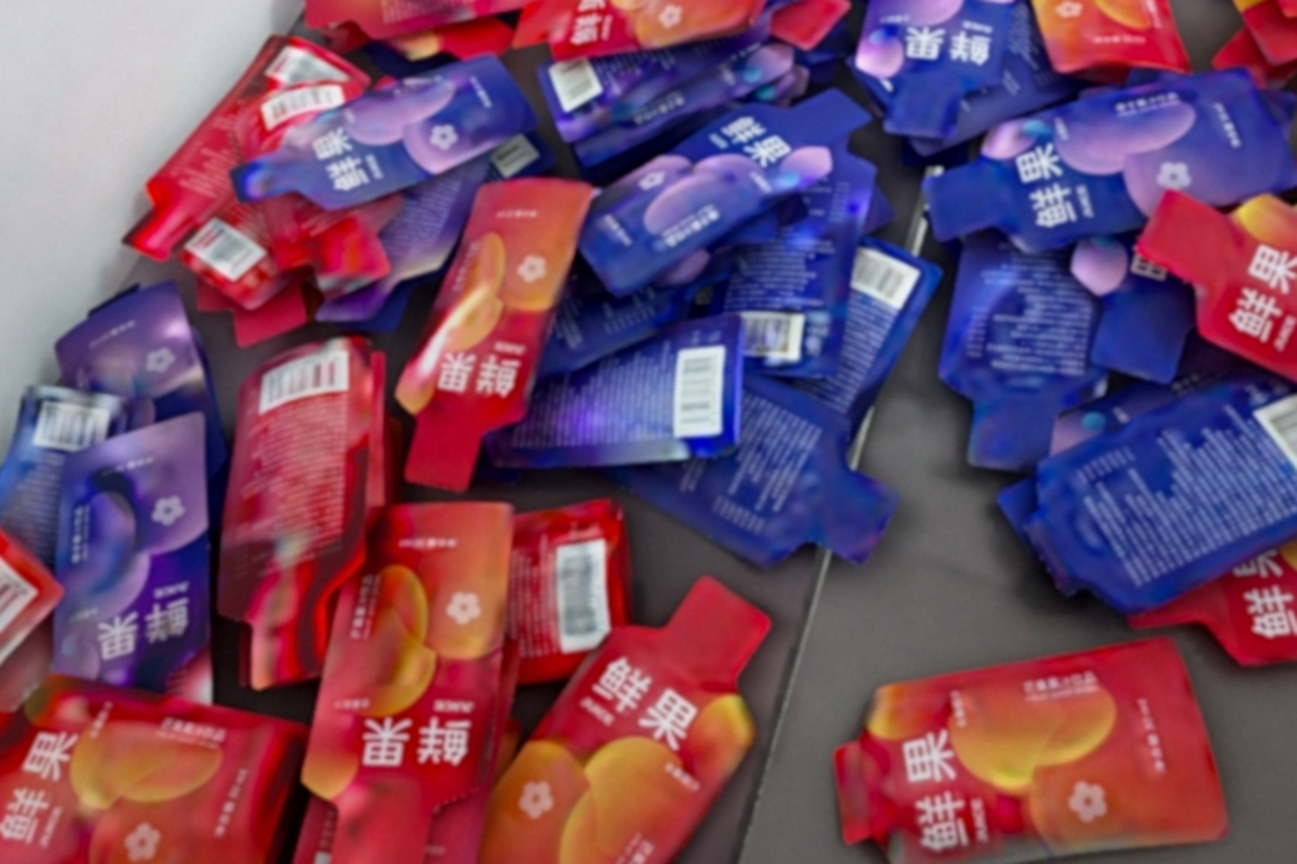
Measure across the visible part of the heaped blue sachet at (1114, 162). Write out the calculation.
Physical span ≈ 14.2 cm
Opposite edges: (929, 208), (1277, 122)
Apparent span = sqrt((1277 - 929)^2 + (208 - 122)^2) = 358 px
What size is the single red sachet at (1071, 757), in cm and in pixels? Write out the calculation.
Physical span ≈ 12.6 cm
Opposite edges: (839, 796), (1206, 735)
Apparent span = sqrt((1206 - 839)^2 + (796 - 735)^2) = 372 px
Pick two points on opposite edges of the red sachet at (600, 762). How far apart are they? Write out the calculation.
Physical span ≈ 6.7 cm
Opposite edges: (541, 724), (697, 825)
Apparent span = sqrt((697 - 541)^2 + (825 - 724)^2) = 186 px
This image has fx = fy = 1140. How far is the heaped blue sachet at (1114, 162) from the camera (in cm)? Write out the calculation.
Depth = focal length * physical span / apparent span = 1140 * 14.2 / 358 = 45.2 cm
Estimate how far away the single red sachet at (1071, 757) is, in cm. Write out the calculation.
Depth = focal length * physical span / apparent span = 1140 * 12.6 / 372 = 38.6 cm
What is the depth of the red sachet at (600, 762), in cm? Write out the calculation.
Depth = focal length * physical span / apparent span = 1140 * 6.7 / 186 = 41.1 cm
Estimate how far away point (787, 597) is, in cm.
43.7
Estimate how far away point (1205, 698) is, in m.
0.40
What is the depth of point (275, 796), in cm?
40.3
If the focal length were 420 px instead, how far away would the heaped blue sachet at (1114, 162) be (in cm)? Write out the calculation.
Depth = focal length * physical span / apparent span = 420 * 14.2 / 358 = 16.7 cm
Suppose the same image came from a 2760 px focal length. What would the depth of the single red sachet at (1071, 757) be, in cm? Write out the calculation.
Depth = focal length * physical span / apparent span = 2760 * 12.6 / 372 = 93.5 cm
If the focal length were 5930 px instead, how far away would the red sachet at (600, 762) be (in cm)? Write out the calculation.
Depth = focal length * physical span / apparent span = 5930 * 6.7 / 186 = 213.6 cm
